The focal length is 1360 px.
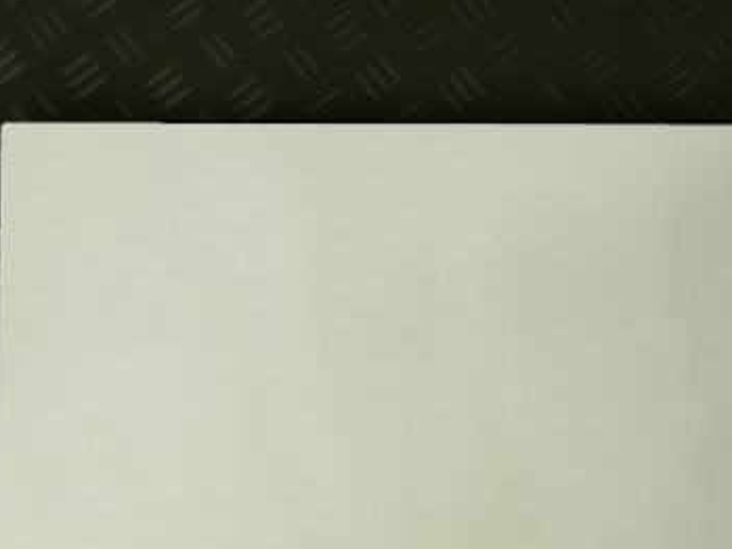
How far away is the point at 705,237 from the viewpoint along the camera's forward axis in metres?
0.186

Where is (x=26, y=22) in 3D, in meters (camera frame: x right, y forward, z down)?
(-0.049, 0.201, -0.037)

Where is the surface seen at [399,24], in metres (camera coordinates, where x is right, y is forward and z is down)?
(0.005, 0.198, -0.037)

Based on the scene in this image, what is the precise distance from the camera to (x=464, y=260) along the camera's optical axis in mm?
188

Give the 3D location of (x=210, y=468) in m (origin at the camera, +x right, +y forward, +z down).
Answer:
(-0.021, 0.188, 0.027)

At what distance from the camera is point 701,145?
18.7 centimetres

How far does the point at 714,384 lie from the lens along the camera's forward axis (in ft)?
0.607

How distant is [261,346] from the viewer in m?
0.189

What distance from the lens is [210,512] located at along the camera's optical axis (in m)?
0.188

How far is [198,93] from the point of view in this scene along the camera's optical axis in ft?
0.653

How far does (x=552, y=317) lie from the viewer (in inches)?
7.35

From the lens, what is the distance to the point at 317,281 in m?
0.189
